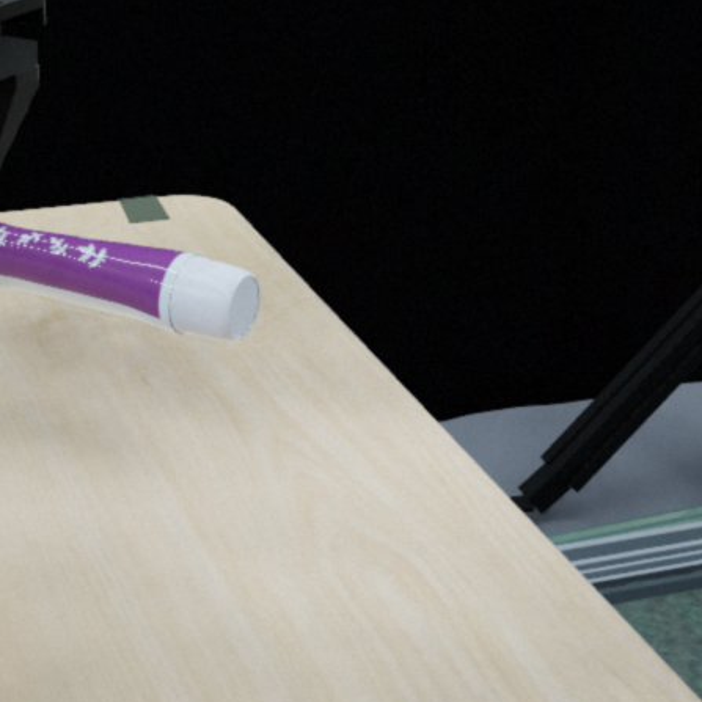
- Given point [297, 324] and point [40, 124], return the one farther from the camera.
- point [40, 124]
- distance from point [490, 274] to point [649, 248]? Report lengths in meters.
- 0.20 m
- Could you check which is nearer to the camera, point [490, 274] or point [154, 541]?
- point [154, 541]
- From where this photo was taken, how far away is point [16, 29]? Report lengths in meters.
- 1.89 m
- Now find how far point [547, 123] is from point [40, 124]. Report lengths in meters.
- 0.57 m
- Camera-to-point [649, 248] range? Report lengths in meters.
- 2.21 m
